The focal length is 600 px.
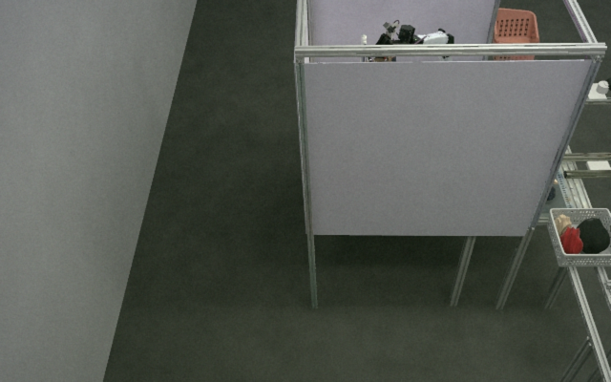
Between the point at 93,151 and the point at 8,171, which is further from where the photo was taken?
the point at 93,151

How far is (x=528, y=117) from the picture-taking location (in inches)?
90.05

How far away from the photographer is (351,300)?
342.8cm

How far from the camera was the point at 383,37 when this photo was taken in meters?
2.822

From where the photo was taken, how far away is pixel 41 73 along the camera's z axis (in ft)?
8.380

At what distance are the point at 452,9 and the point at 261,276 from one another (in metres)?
1.882

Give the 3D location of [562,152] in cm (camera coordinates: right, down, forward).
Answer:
(103.0, -15.5, 240.1)

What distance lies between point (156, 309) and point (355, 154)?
166.4 cm

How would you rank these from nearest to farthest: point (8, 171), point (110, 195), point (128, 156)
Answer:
1. point (8, 171)
2. point (110, 195)
3. point (128, 156)

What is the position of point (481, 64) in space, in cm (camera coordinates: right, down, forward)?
(62.0, -44.5, 211.0)

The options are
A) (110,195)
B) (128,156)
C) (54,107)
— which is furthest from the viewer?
(128,156)

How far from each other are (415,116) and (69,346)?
188.1cm

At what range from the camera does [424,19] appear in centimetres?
339.7

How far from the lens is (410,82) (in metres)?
2.184

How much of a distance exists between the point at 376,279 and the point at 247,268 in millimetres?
770

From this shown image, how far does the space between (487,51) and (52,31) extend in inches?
73.42

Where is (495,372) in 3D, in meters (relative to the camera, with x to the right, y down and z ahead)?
(0.982, 0.942, 3.107)

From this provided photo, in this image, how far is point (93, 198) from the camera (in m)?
3.084

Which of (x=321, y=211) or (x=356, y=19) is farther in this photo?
(x=356, y=19)

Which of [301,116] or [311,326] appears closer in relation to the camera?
[301,116]

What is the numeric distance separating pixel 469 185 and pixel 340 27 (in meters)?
1.350

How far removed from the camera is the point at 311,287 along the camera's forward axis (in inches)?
127.53

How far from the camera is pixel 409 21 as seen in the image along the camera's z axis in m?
3.407
